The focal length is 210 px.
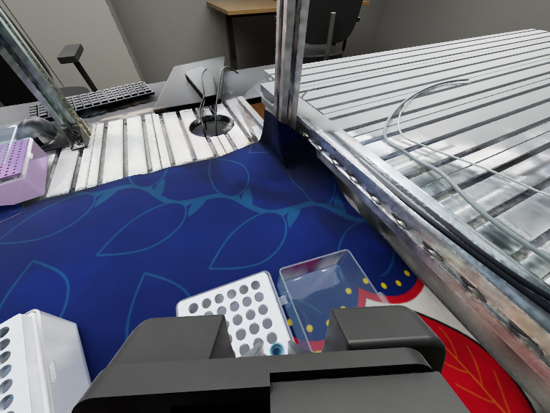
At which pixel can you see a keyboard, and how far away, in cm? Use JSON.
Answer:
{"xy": [112, 95], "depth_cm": 56.2}

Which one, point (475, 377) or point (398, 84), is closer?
point (475, 377)

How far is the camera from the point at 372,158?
27.4 centimetres

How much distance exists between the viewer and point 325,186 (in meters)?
0.332

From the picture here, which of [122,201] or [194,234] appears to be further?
[122,201]

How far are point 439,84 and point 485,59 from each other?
295mm

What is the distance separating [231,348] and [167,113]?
0.592 meters

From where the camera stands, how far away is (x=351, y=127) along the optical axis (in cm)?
33.0

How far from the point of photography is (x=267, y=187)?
34.4cm

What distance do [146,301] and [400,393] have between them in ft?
0.868

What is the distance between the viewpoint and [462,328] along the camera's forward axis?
0.210 m

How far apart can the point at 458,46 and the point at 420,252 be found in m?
0.814

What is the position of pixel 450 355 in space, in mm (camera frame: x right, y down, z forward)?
(167, 141, 196)

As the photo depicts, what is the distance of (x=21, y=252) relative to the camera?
266 mm

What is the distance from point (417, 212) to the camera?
214mm

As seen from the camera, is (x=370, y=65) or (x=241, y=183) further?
(x=370, y=65)

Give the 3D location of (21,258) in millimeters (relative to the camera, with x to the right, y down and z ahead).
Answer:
(-320, 66, 261)

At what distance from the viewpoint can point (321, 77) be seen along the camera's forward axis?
476 millimetres
